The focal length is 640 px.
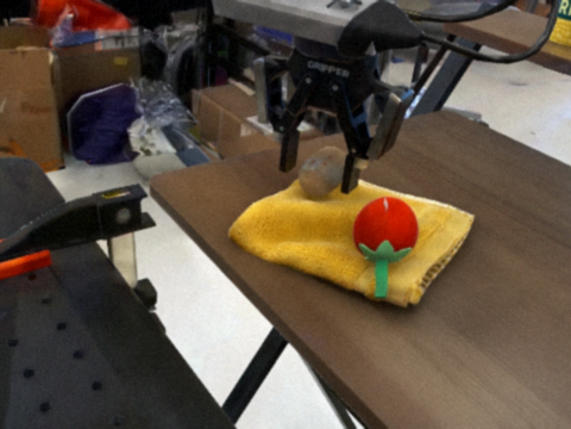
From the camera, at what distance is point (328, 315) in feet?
1.606

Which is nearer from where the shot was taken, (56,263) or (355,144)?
(56,263)

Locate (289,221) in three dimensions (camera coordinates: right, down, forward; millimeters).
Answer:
(4, 6, 561)

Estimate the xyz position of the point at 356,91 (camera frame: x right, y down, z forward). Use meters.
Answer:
(0.059, -0.103, 0.536)

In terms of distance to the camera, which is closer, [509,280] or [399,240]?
[399,240]

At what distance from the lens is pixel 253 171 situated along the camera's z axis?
2.253 feet

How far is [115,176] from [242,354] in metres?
0.913

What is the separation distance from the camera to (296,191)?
611 mm

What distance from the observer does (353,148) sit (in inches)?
21.86

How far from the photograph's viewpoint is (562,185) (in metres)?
0.709

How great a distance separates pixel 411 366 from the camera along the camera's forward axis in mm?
449

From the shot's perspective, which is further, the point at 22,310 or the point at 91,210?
the point at 91,210

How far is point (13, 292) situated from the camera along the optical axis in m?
0.363

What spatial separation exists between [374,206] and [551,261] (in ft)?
0.617

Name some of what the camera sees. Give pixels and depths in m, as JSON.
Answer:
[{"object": "toy potato", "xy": [321, 180], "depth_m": 0.587}, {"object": "red tomato toy", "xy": [386, 240], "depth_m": 0.495}]

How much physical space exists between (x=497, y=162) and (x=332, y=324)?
369 millimetres

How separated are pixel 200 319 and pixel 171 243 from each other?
335 millimetres

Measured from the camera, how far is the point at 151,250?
1.760 m
